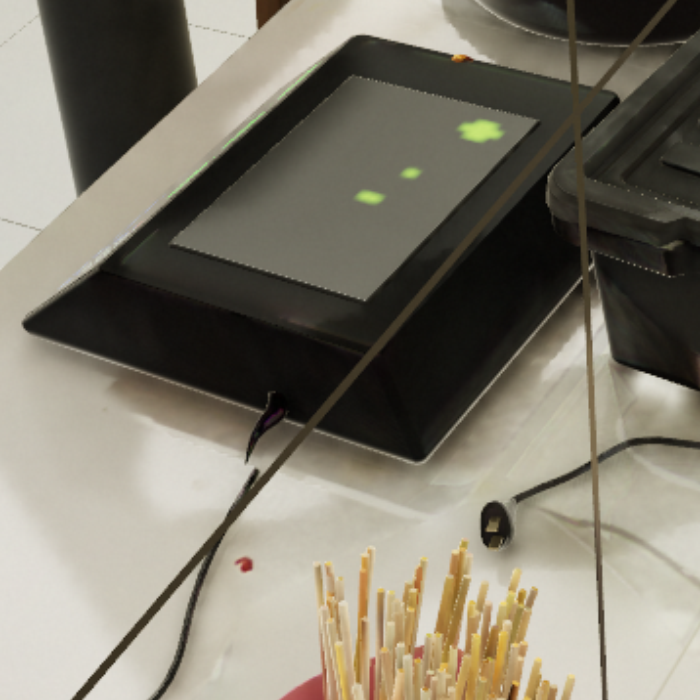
the spot at x=352, y=208 z-depth - 5.2 feet.
the spot at x=403, y=427 camera distance - 4.8 feet.
estimated 3D distance, the spot at x=403, y=427 to the spot at x=466, y=243 - 2.8 feet.
viewer distance to the spot at x=38, y=42 - 12.3 feet.
the spot at x=638, y=14 to the spot at x=20, y=143 dist - 6.0 feet.
